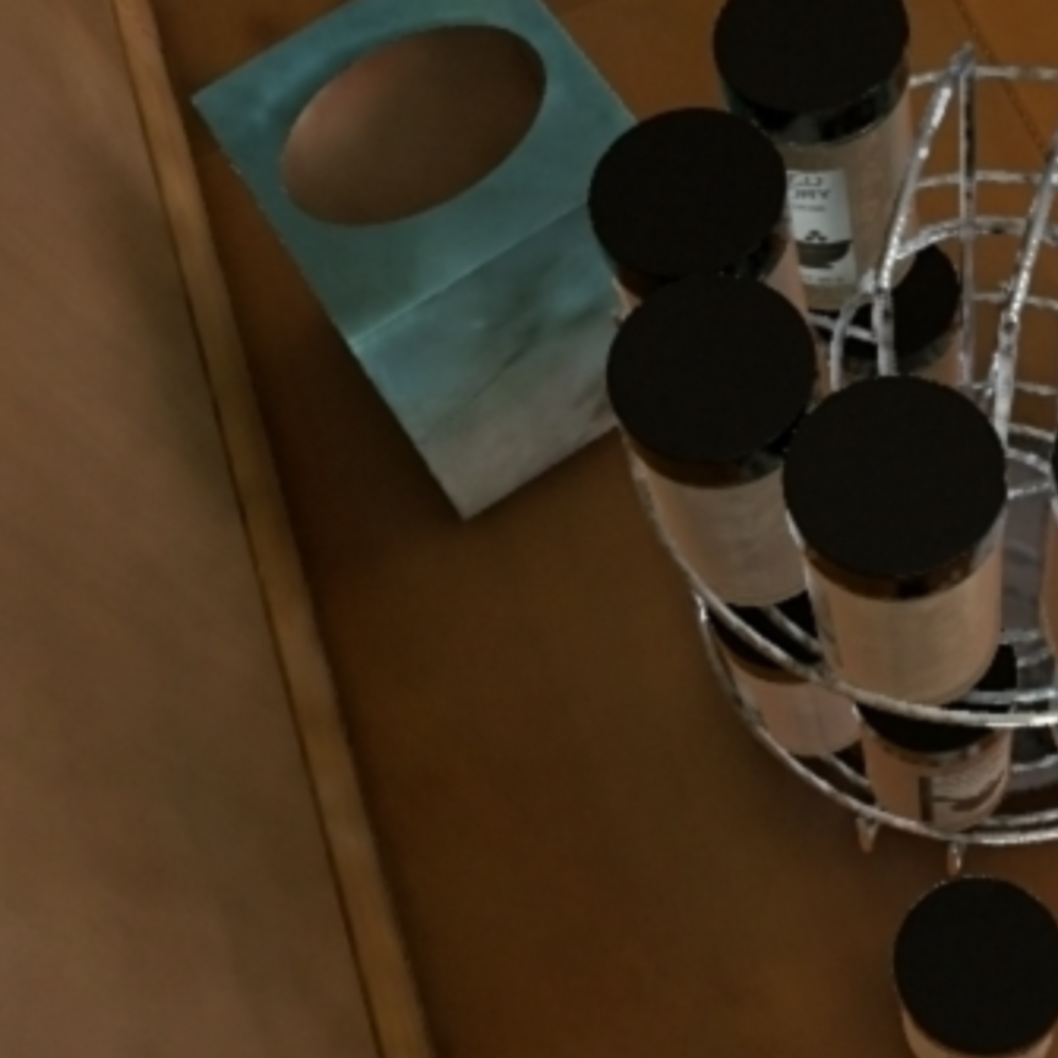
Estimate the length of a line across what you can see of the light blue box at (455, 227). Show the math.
True size ≈ 10.8 cm
Endpoints: (325, 311), (631, 116)
Size in the image = √((631 - 325)² + (311 - 116)²) = 363 px
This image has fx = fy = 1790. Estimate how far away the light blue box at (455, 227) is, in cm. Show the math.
Depth = focal length · true size / size in the image = 1790 · 10.8 / 363 = 53.3 cm
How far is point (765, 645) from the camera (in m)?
0.409
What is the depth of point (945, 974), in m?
0.450
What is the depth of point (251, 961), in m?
0.452
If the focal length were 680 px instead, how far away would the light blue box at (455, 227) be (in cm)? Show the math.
Depth = focal length · true size / size in the image = 680 · 10.8 / 363 = 20.2 cm
